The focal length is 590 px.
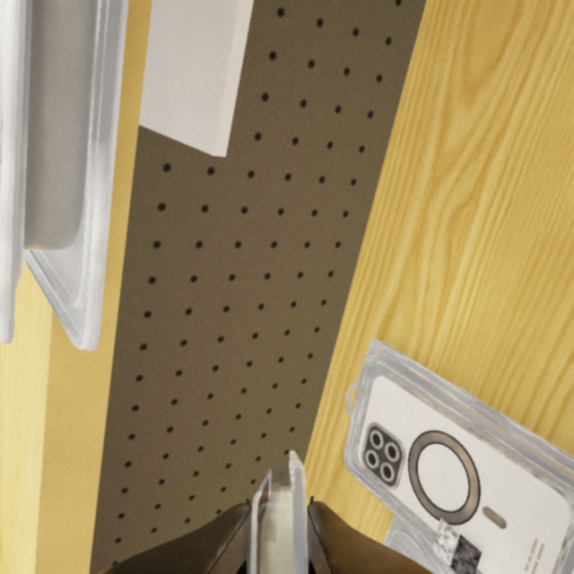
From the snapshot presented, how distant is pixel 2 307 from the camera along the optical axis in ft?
0.332

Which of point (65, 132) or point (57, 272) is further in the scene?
point (57, 272)

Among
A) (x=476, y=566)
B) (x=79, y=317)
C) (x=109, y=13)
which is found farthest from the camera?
(x=476, y=566)

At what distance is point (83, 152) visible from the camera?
0.104 meters

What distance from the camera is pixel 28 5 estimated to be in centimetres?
9.0

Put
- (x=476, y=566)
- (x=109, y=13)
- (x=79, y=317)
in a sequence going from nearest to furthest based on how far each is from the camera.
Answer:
(x=109, y=13) → (x=79, y=317) → (x=476, y=566)

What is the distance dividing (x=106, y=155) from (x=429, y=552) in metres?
0.367

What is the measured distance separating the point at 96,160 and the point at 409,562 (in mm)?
88

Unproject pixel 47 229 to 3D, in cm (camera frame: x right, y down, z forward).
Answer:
(-4.3, -1.0, 10.7)

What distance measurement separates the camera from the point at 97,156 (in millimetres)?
97

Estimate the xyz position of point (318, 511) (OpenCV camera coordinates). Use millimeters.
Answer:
(8, 56, 148)

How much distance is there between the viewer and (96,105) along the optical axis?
0.095 metres

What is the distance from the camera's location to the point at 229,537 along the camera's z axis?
0.124 meters

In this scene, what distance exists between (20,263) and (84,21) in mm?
42

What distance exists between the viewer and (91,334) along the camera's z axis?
0.353 ft

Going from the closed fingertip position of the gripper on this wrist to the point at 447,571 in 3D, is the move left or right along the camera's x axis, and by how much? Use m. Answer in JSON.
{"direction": "right", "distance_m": 0.103}

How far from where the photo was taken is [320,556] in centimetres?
11.9

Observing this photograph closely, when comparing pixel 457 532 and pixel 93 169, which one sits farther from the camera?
pixel 457 532

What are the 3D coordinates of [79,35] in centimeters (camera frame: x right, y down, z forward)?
(-3.4, -4.1, 9.6)

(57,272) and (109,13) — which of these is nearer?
(109,13)

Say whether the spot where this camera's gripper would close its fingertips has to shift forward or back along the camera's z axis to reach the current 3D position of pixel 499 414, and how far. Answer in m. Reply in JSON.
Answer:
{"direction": "forward", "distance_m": 0.168}

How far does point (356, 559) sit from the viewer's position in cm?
10.7

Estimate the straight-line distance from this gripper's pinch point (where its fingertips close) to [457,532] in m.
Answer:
0.223

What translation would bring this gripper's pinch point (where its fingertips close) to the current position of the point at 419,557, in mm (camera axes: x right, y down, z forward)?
(90, 113, 226)

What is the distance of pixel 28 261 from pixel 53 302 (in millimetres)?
26

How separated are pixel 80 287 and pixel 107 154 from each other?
0.025m

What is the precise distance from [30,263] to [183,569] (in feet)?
0.274
